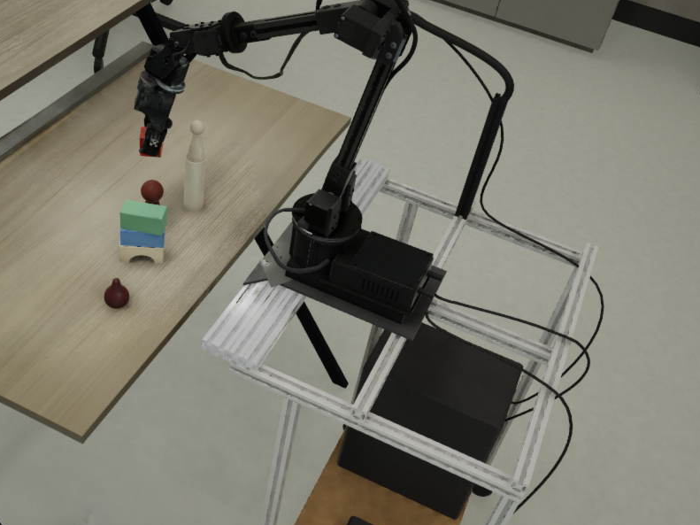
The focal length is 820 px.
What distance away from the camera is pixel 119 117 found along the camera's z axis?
1387 mm

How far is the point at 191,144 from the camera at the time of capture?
1.175 meters

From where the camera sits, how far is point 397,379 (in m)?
1.393

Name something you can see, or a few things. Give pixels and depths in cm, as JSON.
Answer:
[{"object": "cream block", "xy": [126, 255], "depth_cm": 113.1}, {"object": "green rectangular block", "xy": [142, 221], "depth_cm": 109.2}, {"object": "pale cylinder", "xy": [197, 181], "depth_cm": 120.8}]

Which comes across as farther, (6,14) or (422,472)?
(422,472)

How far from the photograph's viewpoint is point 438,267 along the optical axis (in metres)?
1.233

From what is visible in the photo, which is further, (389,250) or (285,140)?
(285,140)

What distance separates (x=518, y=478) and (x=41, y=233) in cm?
72.3

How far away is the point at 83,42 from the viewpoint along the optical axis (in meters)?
1.309

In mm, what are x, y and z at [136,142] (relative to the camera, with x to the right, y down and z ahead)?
(-350, -196, 1343)

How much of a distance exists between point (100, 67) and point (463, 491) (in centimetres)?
194.2

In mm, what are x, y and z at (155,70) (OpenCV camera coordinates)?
(-251, -248, 1058)

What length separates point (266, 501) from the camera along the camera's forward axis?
1.234m

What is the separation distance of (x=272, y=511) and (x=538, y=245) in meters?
0.600

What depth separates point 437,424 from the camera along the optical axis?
1411 mm

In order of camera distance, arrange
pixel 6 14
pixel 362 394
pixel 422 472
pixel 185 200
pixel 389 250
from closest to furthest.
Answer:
pixel 362 394, pixel 389 250, pixel 185 200, pixel 6 14, pixel 422 472

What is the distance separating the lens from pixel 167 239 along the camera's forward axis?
3.896ft

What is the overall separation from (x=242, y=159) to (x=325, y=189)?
31.1cm
